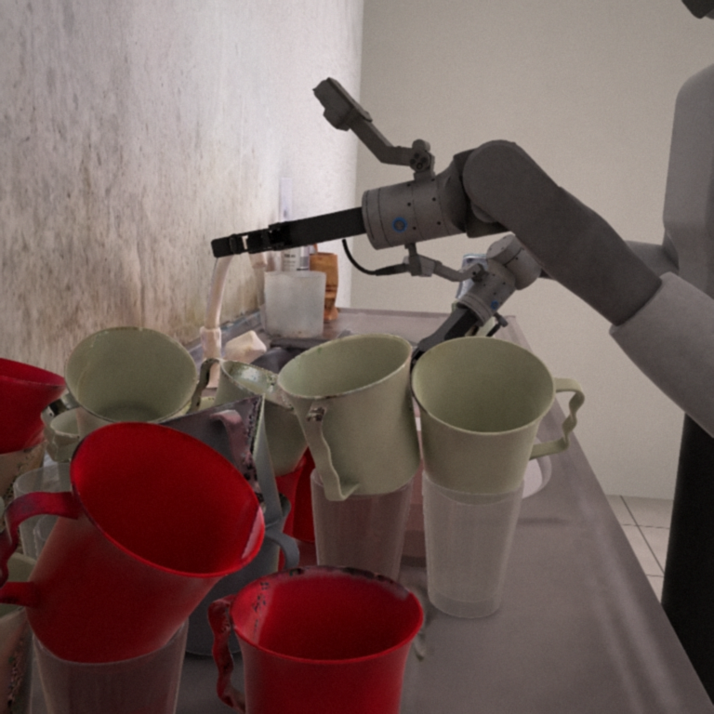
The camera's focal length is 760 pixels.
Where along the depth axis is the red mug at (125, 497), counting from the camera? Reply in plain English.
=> The depth is 36.7cm.
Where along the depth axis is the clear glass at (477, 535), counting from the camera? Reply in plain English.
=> The depth is 49.0cm.
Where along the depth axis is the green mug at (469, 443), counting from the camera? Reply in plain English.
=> The depth is 44.9cm.
